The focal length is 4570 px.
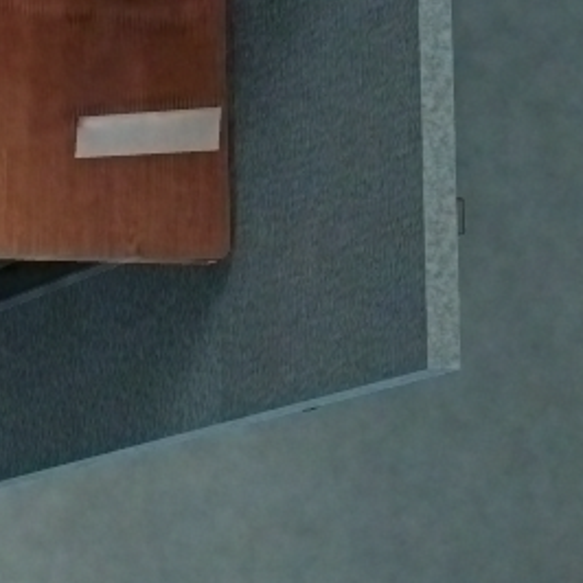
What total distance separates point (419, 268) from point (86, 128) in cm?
32.9

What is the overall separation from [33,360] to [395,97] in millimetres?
681

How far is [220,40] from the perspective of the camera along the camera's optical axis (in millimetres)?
2789

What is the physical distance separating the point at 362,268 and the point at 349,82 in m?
0.110

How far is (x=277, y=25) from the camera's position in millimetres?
2718

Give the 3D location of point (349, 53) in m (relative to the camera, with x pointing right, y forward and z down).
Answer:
(0.033, 2.605, -0.136)

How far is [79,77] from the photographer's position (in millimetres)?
2754

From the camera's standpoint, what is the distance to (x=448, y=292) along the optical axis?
249.6 cm

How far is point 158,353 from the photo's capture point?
290.8 centimetres

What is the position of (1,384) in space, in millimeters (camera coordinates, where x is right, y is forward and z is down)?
(-205, 3229, 66)

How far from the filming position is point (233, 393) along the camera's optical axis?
2.775m

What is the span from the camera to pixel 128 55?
276.7cm

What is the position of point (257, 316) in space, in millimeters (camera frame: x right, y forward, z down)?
(-20, 2739, 15)

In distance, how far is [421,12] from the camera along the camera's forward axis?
2.510 metres

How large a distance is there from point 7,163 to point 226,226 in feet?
0.470

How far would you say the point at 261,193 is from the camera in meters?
2.736
